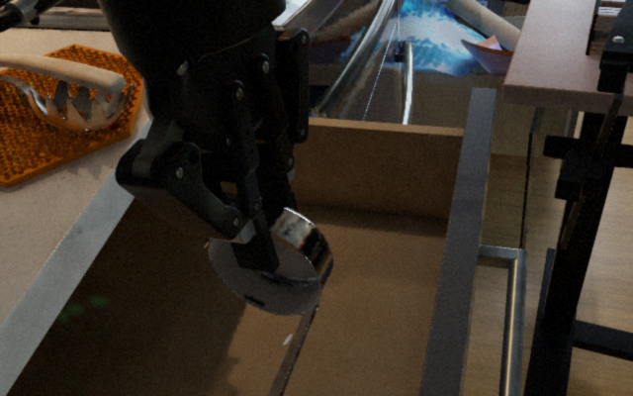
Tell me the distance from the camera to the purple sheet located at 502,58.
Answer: I'd say 141.1 cm.
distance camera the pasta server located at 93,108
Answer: About 45.9 cm.
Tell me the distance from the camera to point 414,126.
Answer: 58.8 cm, roughly.
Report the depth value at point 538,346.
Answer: 117.7 cm from the camera.
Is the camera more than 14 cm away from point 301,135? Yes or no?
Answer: yes
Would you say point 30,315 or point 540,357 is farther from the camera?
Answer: Point 540,357, by depth.
